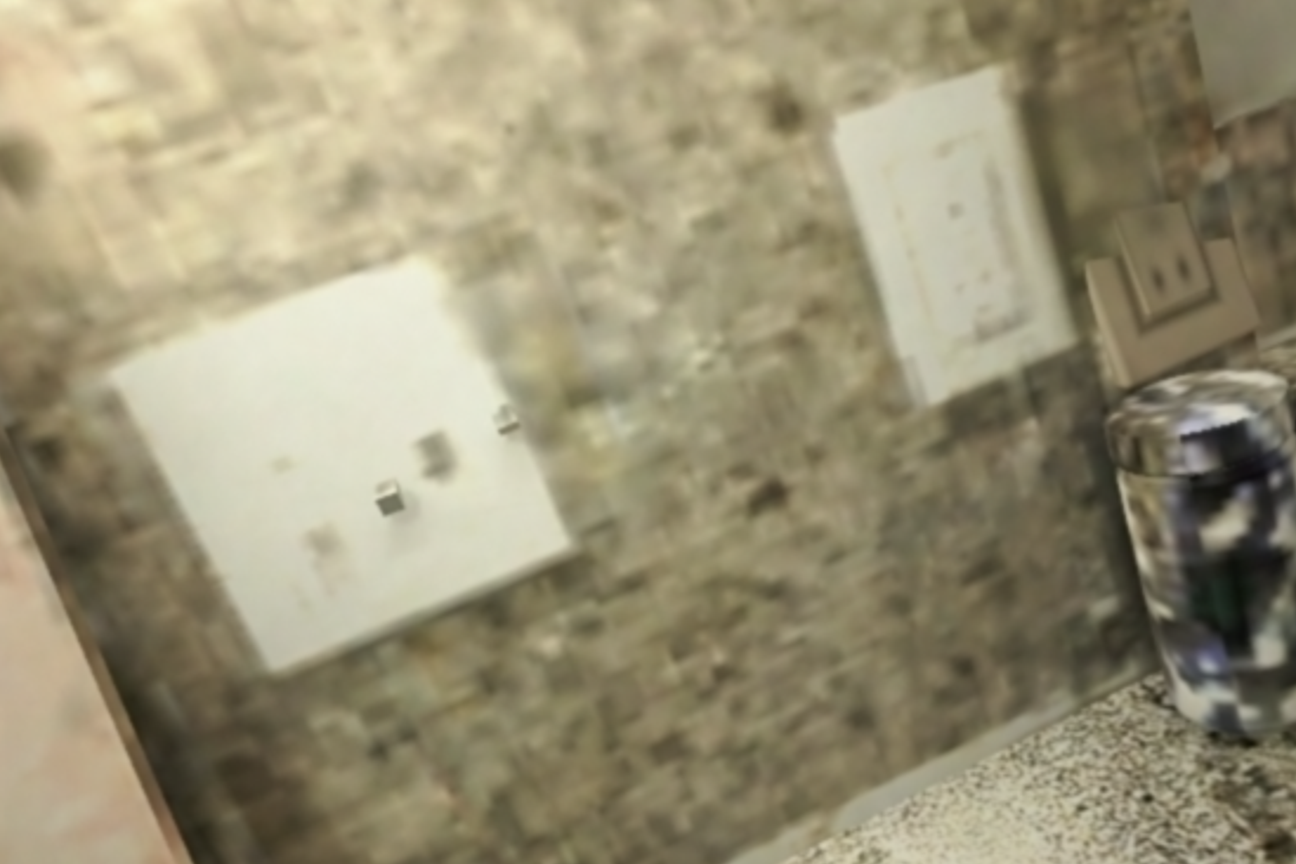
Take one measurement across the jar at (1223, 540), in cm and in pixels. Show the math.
Real size ≈ 14.4 cm
Opposite edges: (1190, 373), (1262, 736)
Apparent size = √((1262 − 1190)² + (736 − 373)²) = 370 px
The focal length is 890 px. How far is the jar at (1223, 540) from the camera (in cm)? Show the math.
Distance from the camera = focal length × real size / apparent size = 890 × 14.4 / 370 = 34.6 cm
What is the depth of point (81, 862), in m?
0.259
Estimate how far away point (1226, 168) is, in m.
0.390
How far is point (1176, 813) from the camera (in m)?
0.328
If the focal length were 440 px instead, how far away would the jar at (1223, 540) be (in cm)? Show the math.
Distance from the camera = focal length × real size / apparent size = 440 × 14.4 / 370 = 17.1 cm
